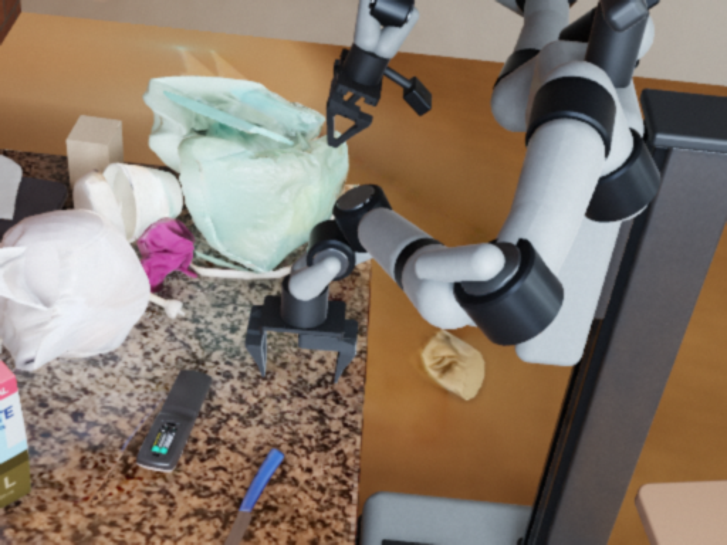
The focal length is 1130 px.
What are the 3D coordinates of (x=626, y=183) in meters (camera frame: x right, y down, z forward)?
(0.283, -0.095, 1.213)

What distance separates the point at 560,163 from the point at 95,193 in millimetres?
834

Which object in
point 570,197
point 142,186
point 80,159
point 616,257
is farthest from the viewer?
point 80,159

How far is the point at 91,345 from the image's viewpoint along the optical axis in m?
1.578

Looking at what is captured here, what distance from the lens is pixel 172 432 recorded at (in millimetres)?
1477

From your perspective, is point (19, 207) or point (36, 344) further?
point (19, 207)

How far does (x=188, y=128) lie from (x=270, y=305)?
487mm

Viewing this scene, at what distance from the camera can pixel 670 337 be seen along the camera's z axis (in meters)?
1.545

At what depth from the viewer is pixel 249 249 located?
173.1 centimetres

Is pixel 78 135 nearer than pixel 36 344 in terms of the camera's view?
No

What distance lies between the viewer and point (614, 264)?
4.784 ft

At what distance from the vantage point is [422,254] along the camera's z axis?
3.606 ft

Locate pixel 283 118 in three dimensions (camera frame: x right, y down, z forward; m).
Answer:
(-0.130, -0.249, 1.825)

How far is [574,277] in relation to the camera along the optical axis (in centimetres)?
144.3

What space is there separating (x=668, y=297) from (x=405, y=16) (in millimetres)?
517

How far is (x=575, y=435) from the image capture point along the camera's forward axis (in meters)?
1.692

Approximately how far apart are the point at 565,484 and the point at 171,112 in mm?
849
